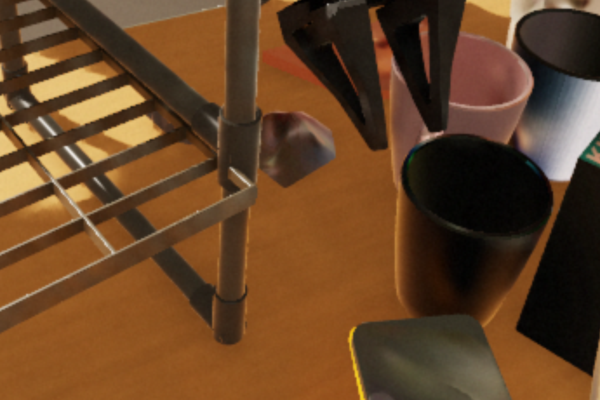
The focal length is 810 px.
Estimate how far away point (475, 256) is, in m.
0.41
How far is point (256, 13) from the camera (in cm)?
31.6
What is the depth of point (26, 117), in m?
0.39
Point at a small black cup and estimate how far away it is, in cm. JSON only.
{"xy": [486, 237], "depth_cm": 39.8}
